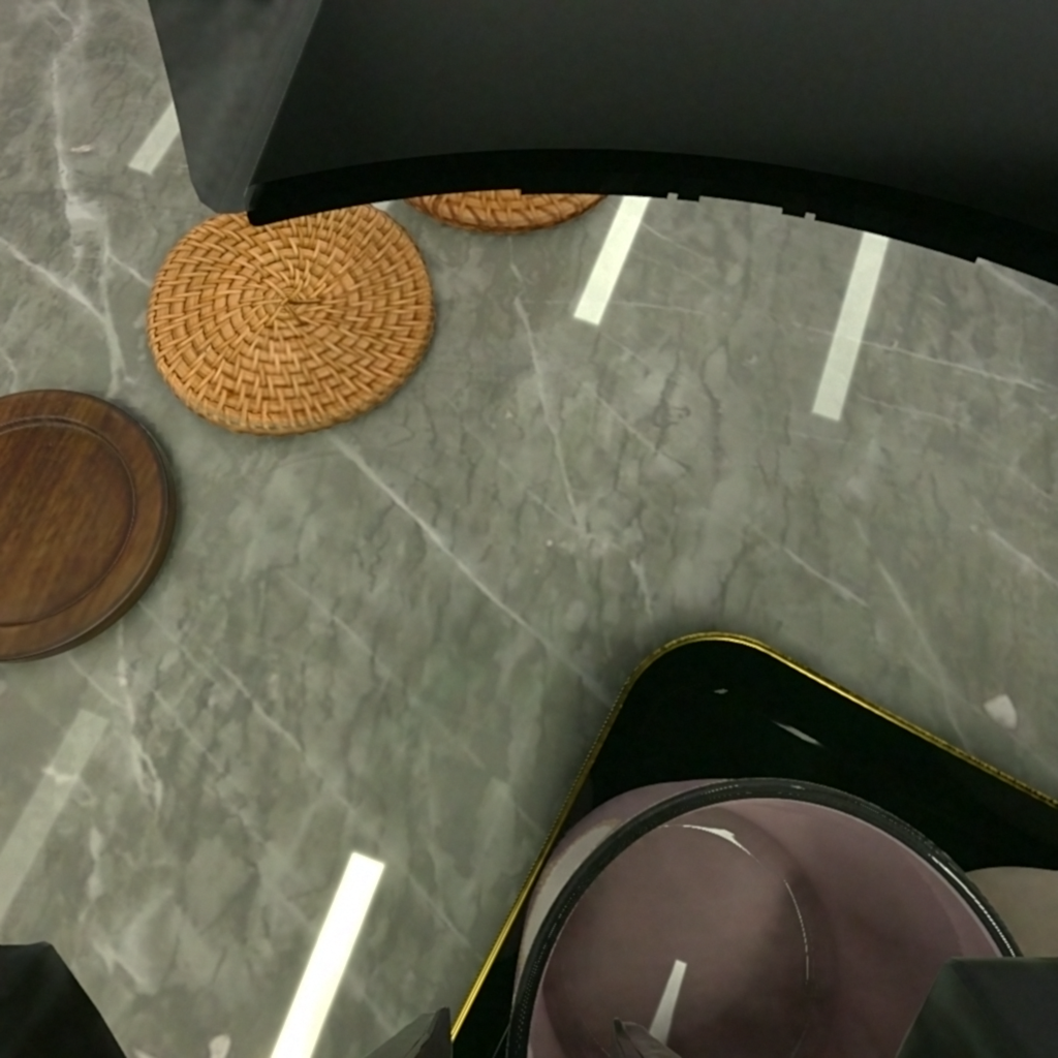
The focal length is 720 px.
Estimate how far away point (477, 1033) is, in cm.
18.4
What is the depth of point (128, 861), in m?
0.206
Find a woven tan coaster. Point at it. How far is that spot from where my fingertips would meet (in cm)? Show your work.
Where the fingertips would meet: pixel (519, 996), depth ≈ 12.0 cm
Woven tan coaster: pixel (316, 307), depth ≈ 25.4 cm
Ahead = object depth − fingertip depth = 25.4 − 12.0 = 13.4 cm
Right of the fingertips ≈ -7.4 cm
Down from the fingertips ≈ -15.6 cm
Total distance = √(ahead² + right² + down²) = √(13.4² + (-7.4)² + (-15.6)²) = 21.9 cm
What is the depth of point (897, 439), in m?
0.249
